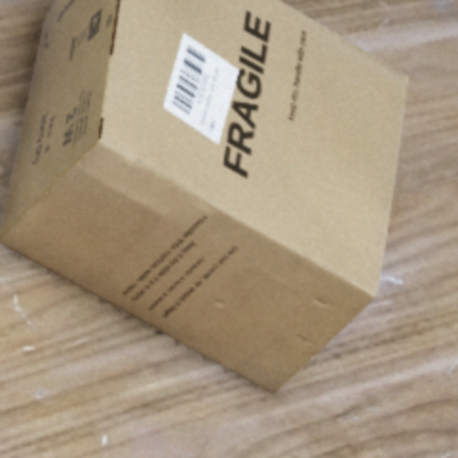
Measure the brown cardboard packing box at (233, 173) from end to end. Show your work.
Physical size: about 18.8 cm
Endpoints: (36, 64), (383, 256)
Size in pixels = sqrt((383 - 36)^2 + (256 - 64)^2) = 397 px
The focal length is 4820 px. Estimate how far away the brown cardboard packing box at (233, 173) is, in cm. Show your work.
Distance from the camera = focal length * physical size / size in pixels = 4820 * 18.8 / 397 = 228.3 cm
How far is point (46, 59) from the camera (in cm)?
224.7
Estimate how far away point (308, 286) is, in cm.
217.6
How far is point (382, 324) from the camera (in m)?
2.304
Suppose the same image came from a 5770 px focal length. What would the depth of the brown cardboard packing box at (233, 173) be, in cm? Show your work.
Distance from the camera = focal length * physical size / size in pixels = 5770 * 18.8 / 397 = 273.2 cm
